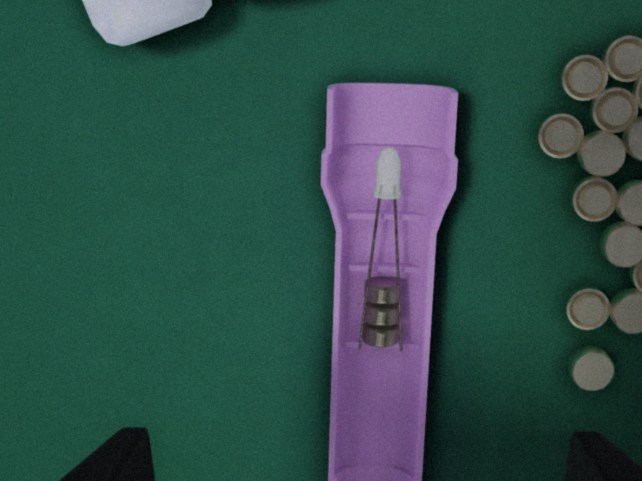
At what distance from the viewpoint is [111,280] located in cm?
18.7

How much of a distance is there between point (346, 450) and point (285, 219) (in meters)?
0.045

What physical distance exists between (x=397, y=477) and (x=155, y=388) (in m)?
0.049

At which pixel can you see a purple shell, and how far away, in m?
(385,225), 0.179 m

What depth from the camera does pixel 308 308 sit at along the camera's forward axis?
0.187 m

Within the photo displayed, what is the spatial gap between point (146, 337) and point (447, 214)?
0.197 feet

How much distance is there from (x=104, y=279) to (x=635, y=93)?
100 millimetres

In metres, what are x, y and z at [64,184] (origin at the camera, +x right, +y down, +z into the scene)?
(-0.046, -0.010, 0.183)

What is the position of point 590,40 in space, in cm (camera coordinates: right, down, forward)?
(4.6, -3.4, 17.5)

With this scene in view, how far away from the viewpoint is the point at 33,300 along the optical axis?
7.40 inches

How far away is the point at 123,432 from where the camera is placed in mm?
112

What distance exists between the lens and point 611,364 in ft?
0.603

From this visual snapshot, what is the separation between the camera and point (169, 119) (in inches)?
7.08

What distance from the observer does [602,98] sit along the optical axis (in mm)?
174

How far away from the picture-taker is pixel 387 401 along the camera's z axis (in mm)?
188
